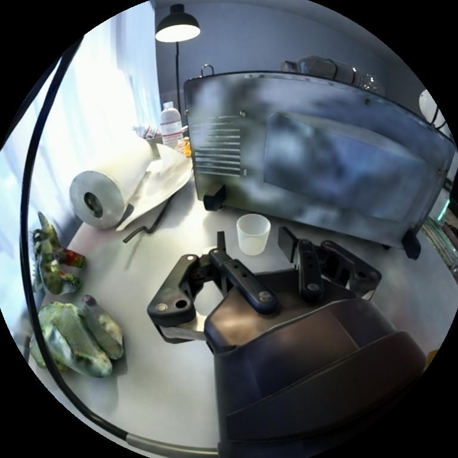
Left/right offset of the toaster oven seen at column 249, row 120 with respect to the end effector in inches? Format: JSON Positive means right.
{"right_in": 0.1}
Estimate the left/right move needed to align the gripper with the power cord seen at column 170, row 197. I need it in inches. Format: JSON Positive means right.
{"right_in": -5.0}
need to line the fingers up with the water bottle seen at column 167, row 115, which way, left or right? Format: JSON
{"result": "left"}
